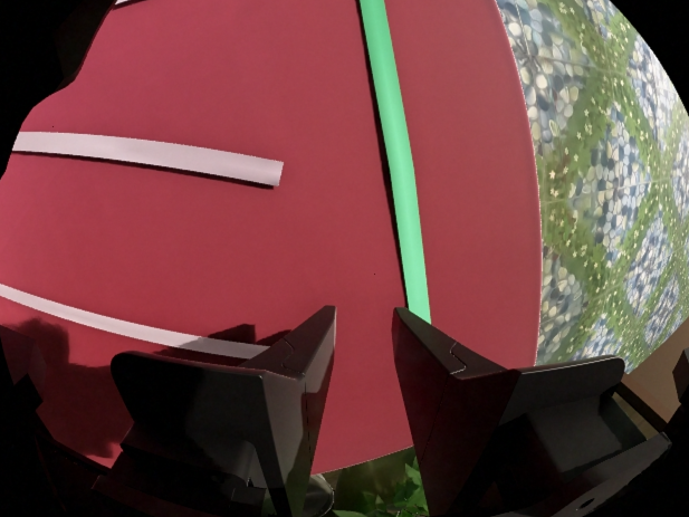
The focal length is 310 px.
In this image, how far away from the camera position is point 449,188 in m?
0.127

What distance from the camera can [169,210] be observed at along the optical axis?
112mm

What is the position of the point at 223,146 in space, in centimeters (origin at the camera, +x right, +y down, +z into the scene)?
(-4.7, -4.4, 10.8)

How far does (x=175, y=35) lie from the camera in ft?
0.289

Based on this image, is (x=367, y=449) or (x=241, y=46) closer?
(x=241, y=46)

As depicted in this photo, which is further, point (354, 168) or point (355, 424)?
point (355, 424)

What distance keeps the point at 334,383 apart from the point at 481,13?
0.659 ft

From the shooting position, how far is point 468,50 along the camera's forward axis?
0.107 meters

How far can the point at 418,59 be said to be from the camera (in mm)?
106

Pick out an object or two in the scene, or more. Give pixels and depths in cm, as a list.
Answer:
- green strip (379, 20): 9.7 cm
- white strip (218, 168): 10.8 cm

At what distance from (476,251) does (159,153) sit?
14.8 cm

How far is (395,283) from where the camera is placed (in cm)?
13.8

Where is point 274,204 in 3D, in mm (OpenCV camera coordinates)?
(-28, -21, 119)

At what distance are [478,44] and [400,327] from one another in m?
0.128

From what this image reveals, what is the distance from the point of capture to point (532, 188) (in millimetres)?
132

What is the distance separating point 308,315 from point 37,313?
0.168 meters

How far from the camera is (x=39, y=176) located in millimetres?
93
